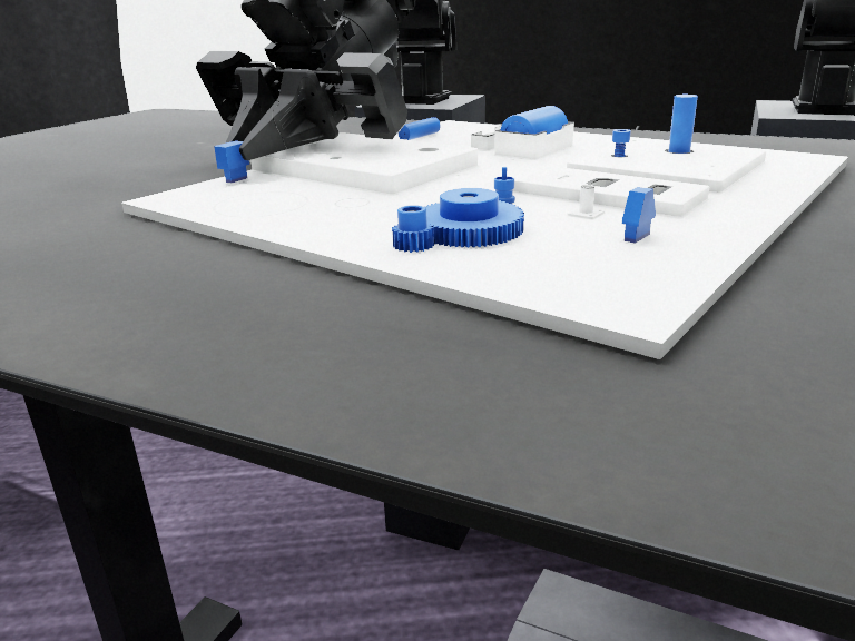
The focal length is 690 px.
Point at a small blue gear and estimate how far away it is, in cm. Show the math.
Pixel: (409, 238)
Opposite edges: (413, 204), (413, 251)
Span in pixels = 251 − 204 = 47 px
Actual span ≈ 2.6 cm
Distance from the camera = focal length × actual span / span in pixels = 690 × 2.6 / 47 = 38.2 cm
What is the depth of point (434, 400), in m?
0.25
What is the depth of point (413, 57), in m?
0.92
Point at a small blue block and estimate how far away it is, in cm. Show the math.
Pixel: (634, 210)
Opposite edges: (632, 242), (646, 188)
Span in pixels = √((646 − 632)² + (242 − 188)²) = 56 px
Actual span ≈ 2.9 cm
Distance from the camera = focal length × actual span / span in pixels = 690 × 2.9 / 56 = 35.7 cm
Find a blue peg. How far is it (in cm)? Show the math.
Pixel: (686, 116)
Opposite edges: (679, 153), (686, 94)
Span in pixels = √((686 − 679)² + (153 − 94)²) = 59 px
Actual span ≈ 4.2 cm
Distance from the camera = focal length × actual span / span in pixels = 690 × 4.2 / 59 = 49.1 cm
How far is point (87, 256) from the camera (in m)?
0.41
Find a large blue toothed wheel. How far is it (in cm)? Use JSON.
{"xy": [450, 228], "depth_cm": 37.0}
